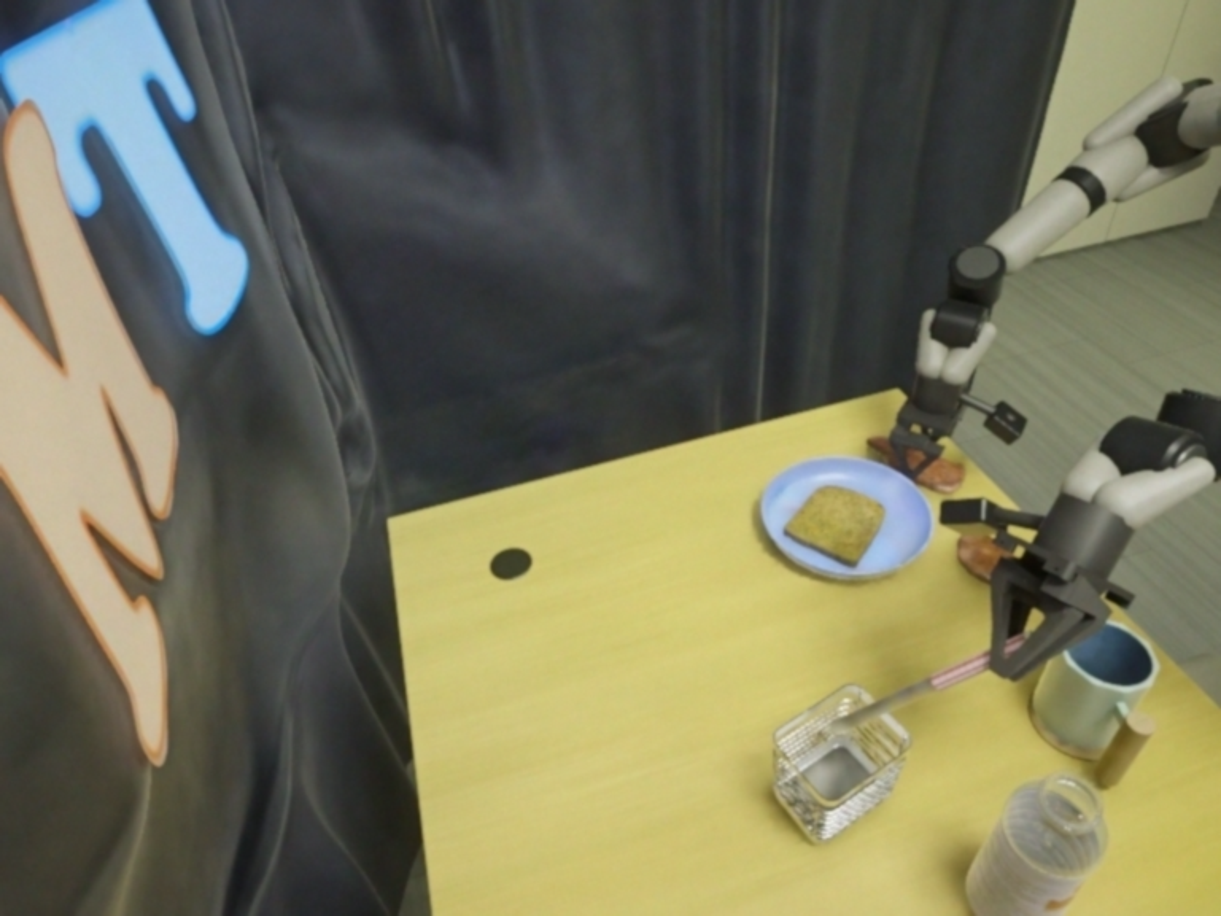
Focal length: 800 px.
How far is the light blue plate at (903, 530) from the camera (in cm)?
98.4
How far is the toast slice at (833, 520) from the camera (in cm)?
102.6
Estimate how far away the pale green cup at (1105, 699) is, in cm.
77.4
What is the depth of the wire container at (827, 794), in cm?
78.7
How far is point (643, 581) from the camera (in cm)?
99.9
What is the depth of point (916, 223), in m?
1.798
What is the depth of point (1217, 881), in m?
0.692
